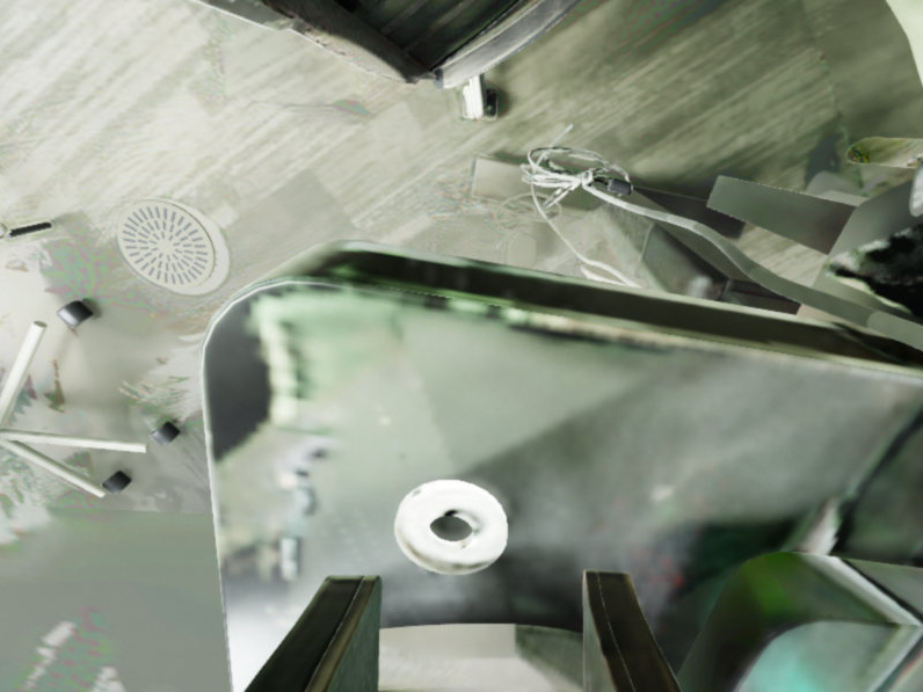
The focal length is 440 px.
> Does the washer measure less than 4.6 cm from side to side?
Yes.
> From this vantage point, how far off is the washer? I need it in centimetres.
About 7.8 cm.
